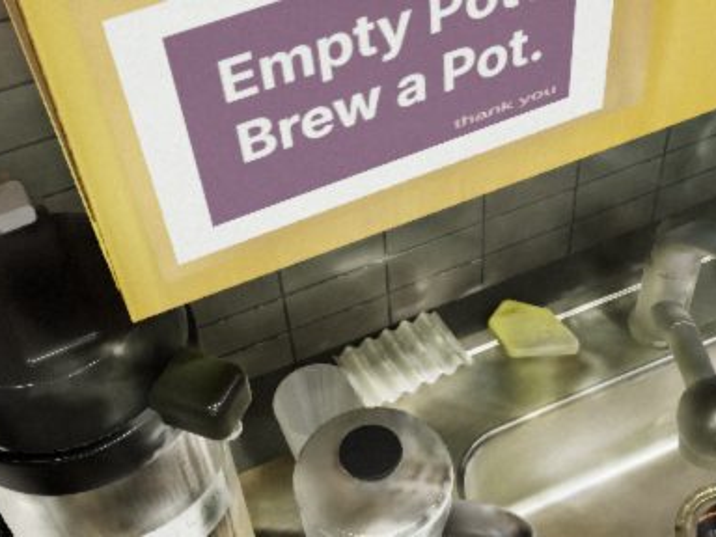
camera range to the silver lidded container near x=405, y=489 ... 68.4 cm
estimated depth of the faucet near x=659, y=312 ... 95.2 cm
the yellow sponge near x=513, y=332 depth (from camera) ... 101.9 cm
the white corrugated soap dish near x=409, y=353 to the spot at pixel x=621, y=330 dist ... 20.3 cm
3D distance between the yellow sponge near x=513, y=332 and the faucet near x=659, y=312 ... 13.8 cm
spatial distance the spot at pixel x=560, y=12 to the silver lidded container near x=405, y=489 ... 34.8 cm
